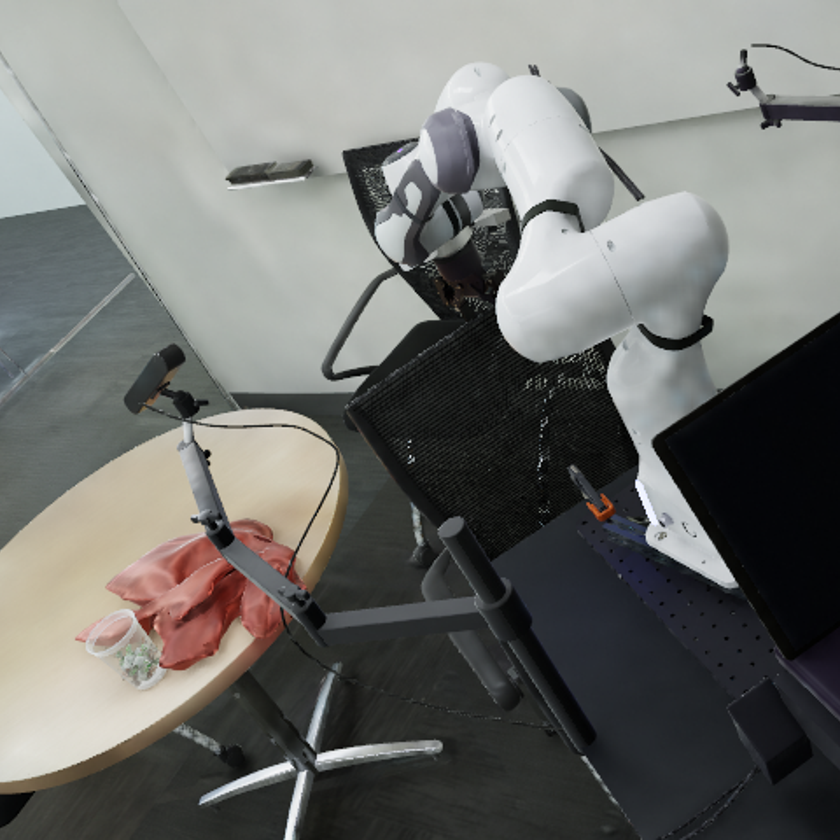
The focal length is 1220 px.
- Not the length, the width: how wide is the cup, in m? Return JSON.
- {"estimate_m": 0.08}
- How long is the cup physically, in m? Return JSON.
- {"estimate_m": 0.14}
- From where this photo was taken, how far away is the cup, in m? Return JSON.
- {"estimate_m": 1.98}
